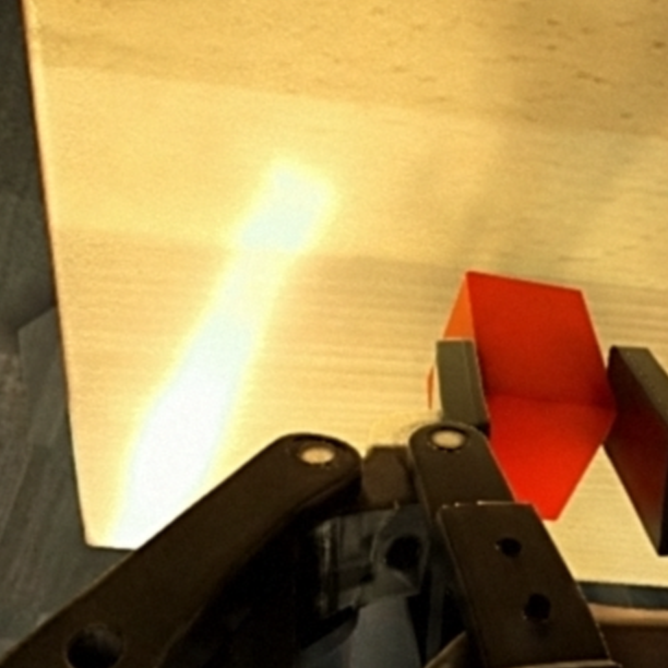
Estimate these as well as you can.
Report the point-to-point distance between the surface at [312, 609] and the surface at [294, 167]. Use inches.
=> I'd say 4 inches.
Give me the range from the camera to the surface at [294, 167]. Use inches.
=> I'd say 7 inches.
What margin of depth does the surface at [277, 242] have over the surface at [312, 609], in inches?
=> About 4 inches.
Depth to the surface at [155, 316], please. Use inches.
=> It's roughly 9 inches from the lens.
Could you figure out which of the surface at [427, 512] and the surface at [76, 262] is farther away?
=> My answer is the surface at [76, 262].
Camera distance of the surface at [310, 203], in inches?
=> 8 inches.
How long would a straight line from the surface at [155, 316] to the surface at [427, 512] be, in inches?
=> Roughly 5 inches.
